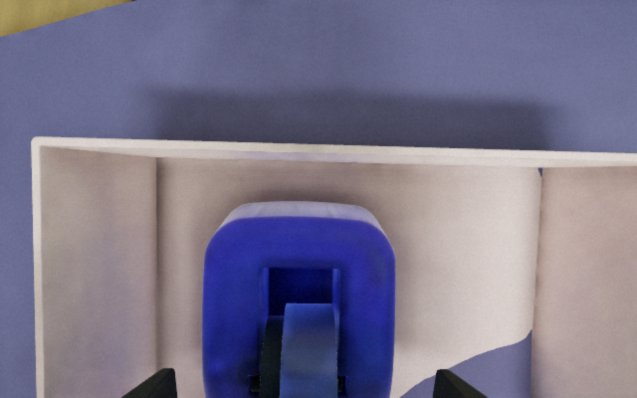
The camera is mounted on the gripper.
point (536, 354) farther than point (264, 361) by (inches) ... 2.4
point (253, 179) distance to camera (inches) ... 6.0
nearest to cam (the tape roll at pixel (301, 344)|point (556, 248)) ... tape roll at pixel (301, 344)
